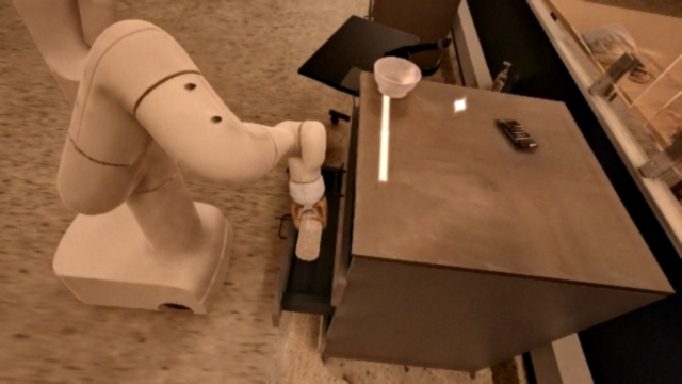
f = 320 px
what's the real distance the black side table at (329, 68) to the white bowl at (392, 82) About 533 mm.
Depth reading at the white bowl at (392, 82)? About 835 mm.
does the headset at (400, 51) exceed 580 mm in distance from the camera Yes.
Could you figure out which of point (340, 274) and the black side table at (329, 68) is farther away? The black side table at (329, 68).
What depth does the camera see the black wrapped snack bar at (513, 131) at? About 844 mm.
